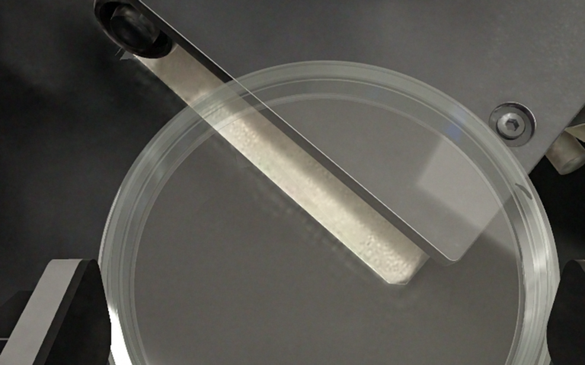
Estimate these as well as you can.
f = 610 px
Depth estimate for pixel (282, 17), please. (in cm) Format: JSON
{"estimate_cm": 17.1}
Depth estimate for pixel (517, 90), please. (in cm) Format: JSON
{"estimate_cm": 16.5}
Depth estimate for pixel (108, 7), please. (in cm) Format: JSON
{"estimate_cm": 29.7}
Depth estimate for pixel (105, 309), please. (in cm) Format: JSON
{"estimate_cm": 11.1}
Depth estimate for pixel (174, 20), please. (in cm) Format: JSON
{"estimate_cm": 17.1}
Depth estimate for pixel (510, 115), please. (in cm) Format: JSON
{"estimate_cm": 16.3}
I want to know how far pixel (510, 115) is from pixel (517, 90). (in cm) Format: JSON
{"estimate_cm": 0.7}
